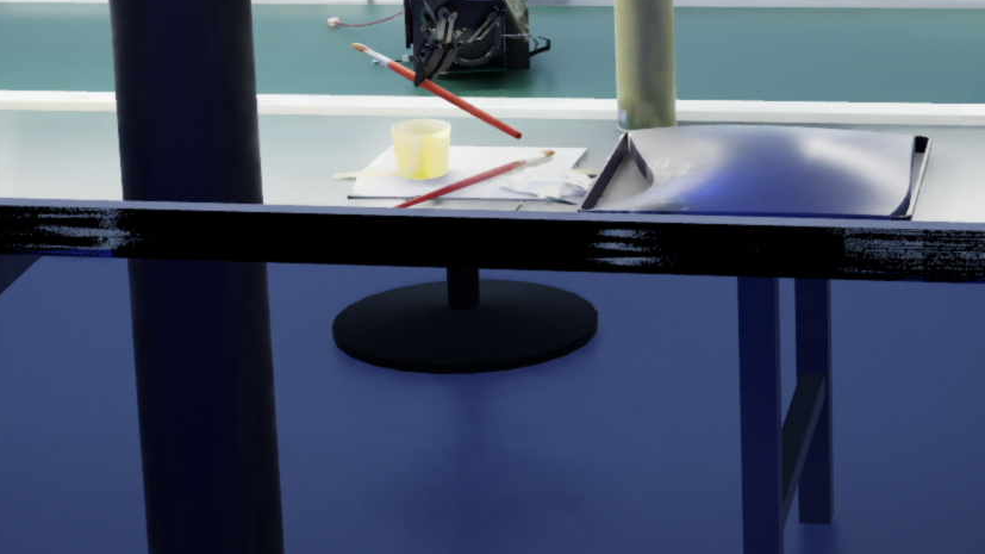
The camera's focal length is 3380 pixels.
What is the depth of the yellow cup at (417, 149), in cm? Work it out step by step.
Physical span ≈ 5.5 cm
Endpoints: (394, 149), (448, 149)
Apparent span = 448 - 394 = 54 px
Depth = focal length * physical span / apparent span = 3380 * 5.5 / 54 = 344.3 cm
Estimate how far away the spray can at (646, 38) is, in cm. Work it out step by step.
Physical span ≈ 6.2 cm
Endpoints: (614, 40), (673, 38)
Apparent span = sqrt((673 - 614)^2 + (40 - 38)^2) = 59 px
Depth = focal length * physical span / apparent span = 3380 * 6.2 / 59 = 355.2 cm
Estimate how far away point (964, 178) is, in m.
3.36
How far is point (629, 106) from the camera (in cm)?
357.3
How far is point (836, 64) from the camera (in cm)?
382.7
